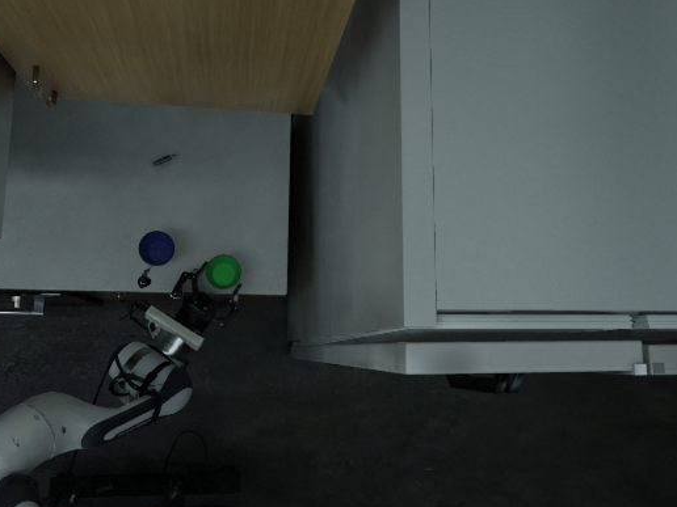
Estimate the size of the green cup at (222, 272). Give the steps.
True size: about 8.4 cm
Endpoints: (211, 284), (236, 259)
Size in pixels = sqrt((236 - 211)^2 + (284 - 259)^2) = 35 px
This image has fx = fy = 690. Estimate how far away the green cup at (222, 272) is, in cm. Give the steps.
Depth = focal length * true size / size in pixels = 690 * 8.4 / 35 = 165.6 cm
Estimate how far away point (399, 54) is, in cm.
86.2
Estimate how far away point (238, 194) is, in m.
1.644
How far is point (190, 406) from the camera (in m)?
2.380
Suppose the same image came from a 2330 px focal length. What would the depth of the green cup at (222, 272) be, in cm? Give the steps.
Depth = focal length * true size / size in pixels = 2330 * 8.4 / 35 = 559.2 cm
